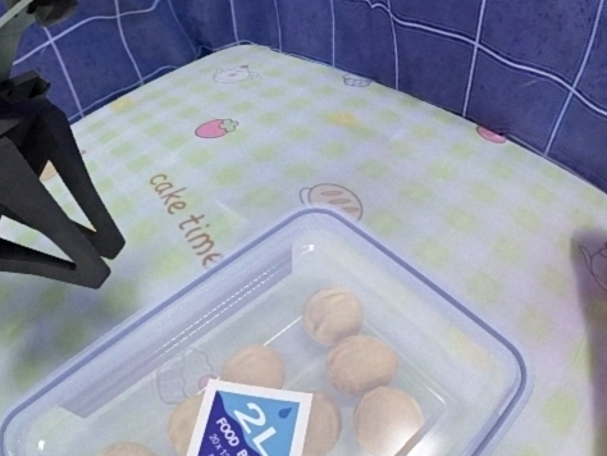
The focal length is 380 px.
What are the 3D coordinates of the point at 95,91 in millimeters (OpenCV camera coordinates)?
(-298, -202, 469)

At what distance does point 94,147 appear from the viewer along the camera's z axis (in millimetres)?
399

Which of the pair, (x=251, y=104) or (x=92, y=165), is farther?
(x=251, y=104)

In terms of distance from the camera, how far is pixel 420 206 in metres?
0.306

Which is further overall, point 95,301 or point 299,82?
point 299,82

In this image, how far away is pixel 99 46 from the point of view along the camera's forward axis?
438mm

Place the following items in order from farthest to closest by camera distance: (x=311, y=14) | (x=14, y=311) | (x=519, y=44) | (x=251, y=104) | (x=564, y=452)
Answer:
(x=311, y=14) > (x=251, y=104) > (x=519, y=44) > (x=14, y=311) > (x=564, y=452)

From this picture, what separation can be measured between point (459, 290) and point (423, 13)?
0.280 meters

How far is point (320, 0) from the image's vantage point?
1.452ft

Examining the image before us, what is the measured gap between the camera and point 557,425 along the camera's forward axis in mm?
175

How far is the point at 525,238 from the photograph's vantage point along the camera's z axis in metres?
0.279

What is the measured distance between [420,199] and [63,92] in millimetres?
472

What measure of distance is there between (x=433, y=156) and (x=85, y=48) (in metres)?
0.466

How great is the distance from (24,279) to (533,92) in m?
0.509

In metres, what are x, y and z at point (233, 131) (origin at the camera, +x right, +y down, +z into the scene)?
(-0.075, -0.105, 0.396)

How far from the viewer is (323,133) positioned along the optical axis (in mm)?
385

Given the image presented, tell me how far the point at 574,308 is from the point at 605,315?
0.031 meters

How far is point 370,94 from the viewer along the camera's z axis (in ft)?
1.465

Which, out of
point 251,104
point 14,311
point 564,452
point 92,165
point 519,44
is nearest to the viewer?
point 564,452

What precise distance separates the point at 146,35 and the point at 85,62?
10.3cm

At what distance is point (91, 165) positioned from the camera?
14.68 inches

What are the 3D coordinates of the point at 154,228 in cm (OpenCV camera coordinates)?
(-12.4, -0.1, 30.0)

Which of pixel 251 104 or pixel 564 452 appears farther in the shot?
pixel 251 104
